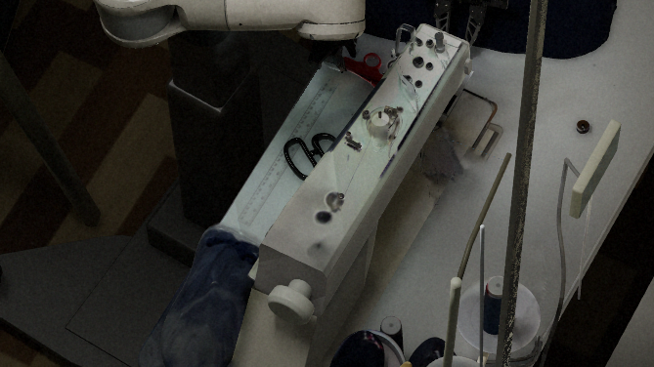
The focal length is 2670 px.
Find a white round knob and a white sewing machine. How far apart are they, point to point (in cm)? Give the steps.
White round knob: pixel (287, 307), depth ≈ 395.1 cm
White sewing machine: pixel (346, 190), depth ≈ 400.9 cm
Offset in the image plane ≈ 19.3 cm
Depth offset = 400.9 − 395.1 = 5.8 cm
Total distance = √(offset in the image plane² + depth offset²) = √(19.3² + 5.8²) = 20.2 cm
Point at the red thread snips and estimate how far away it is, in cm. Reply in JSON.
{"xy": [358, 67], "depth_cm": 435.4}
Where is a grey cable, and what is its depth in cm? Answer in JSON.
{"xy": [561, 192], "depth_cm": 396.5}
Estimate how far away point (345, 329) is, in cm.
414.8
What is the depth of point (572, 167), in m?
3.833
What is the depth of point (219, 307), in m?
4.123
